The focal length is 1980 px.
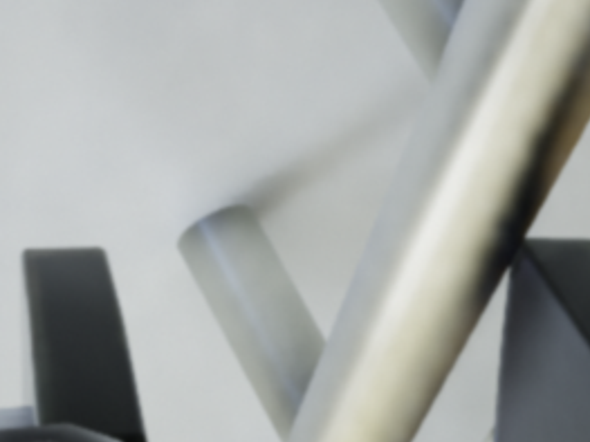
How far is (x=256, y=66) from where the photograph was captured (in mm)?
195

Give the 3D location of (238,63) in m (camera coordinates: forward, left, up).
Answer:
(0.193, 0.005, 0.015)

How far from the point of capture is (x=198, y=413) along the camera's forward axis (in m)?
0.282

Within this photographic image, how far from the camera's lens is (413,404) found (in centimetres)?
18.9

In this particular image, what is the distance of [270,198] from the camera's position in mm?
226

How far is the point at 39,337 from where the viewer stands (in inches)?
5.77

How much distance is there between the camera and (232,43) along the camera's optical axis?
7.42 inches

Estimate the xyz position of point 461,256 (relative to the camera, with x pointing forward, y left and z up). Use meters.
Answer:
(0.161, -0.013, -0.003)

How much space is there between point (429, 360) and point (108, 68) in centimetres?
3.9

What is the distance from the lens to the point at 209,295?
0.221 m

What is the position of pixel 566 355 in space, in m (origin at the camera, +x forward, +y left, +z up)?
(0.157, -0.021, -0.010)

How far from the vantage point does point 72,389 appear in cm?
13.9

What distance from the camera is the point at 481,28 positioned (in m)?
0.137
